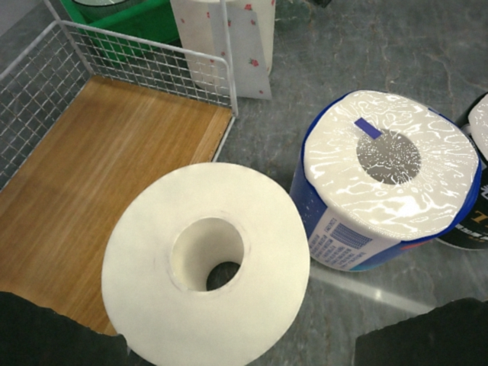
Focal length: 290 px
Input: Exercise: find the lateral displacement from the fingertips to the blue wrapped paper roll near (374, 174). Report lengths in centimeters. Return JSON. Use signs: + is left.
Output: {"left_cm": -8.0}
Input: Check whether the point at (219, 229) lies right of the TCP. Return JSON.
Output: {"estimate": false}
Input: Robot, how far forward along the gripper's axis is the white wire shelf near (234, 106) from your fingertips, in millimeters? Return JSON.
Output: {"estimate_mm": 256}
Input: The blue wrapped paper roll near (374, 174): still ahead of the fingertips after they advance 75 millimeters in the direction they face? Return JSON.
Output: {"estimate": true}
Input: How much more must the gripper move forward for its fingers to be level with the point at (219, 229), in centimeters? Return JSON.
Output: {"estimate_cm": 10.4}
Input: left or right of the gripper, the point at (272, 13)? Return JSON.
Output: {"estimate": "right"}
